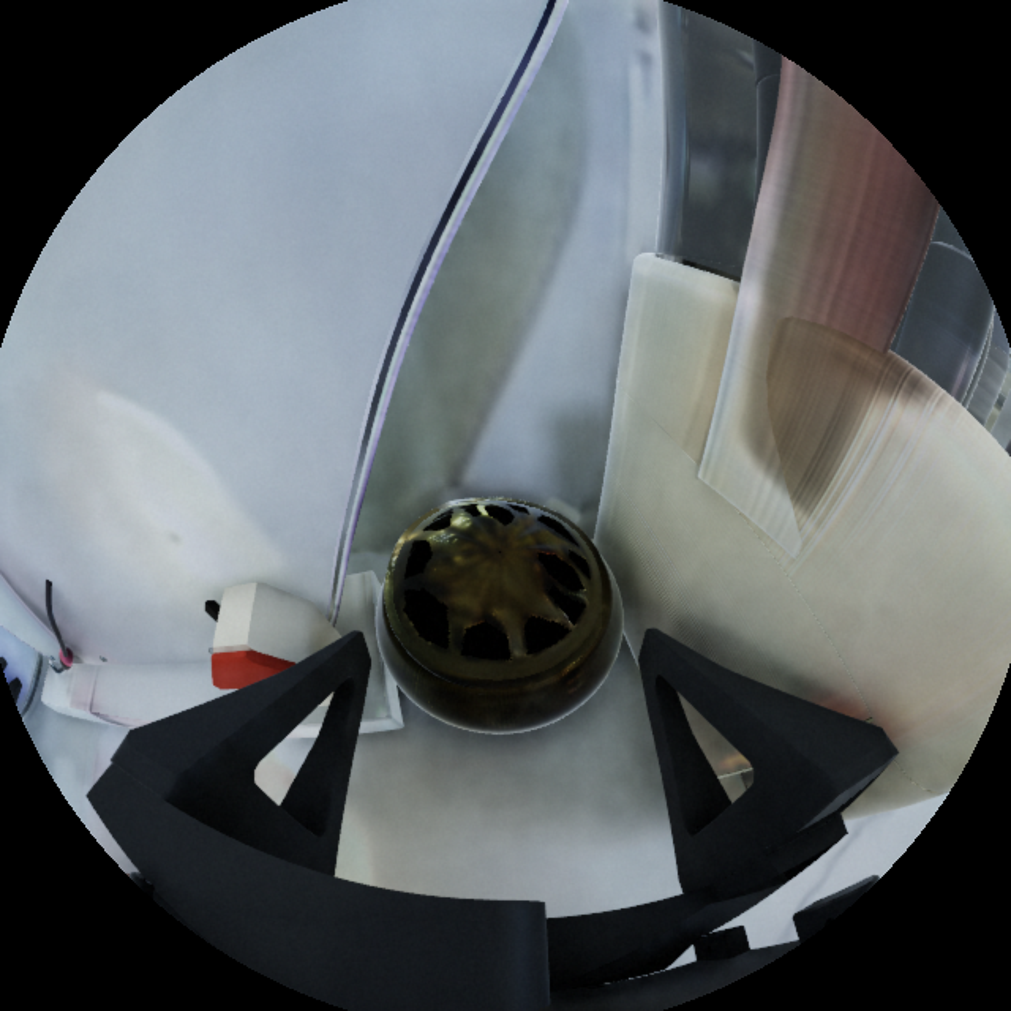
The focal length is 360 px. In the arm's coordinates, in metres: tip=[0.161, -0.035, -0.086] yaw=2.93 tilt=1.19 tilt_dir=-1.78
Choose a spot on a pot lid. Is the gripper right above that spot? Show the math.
Pot lid: pixel (457, 575)
Where the gripper would land: (504, 659)
Gap right in the image: about -0.014 m
Gap up in the image: about 0.022 m
Image right, in the arm's axes = (cos(yaw), sin(yaw)) = (cos(2.93), sin(2.93)) = (-0.978, 0.210)
Image up, in the arm's axes = (-sin(yaw), cos(yaw)) = (-0.210, -0.978)
Move = gap right * image right + gap up * image up = -0.014 * (-0.978, 0.210) + 0.022 * (-0.210, -0.978) = (0.009, -0.024) m
Target = tip + move = (0.161, -0.035) + (0.009, -0.024) = (0.170, -0.059) m
Length of the move = sqrt(0.009^2 + (-0.024)^2) = 0.026 m
Lined up (within 0.02 m)? 0.026 >= 0.02, so no
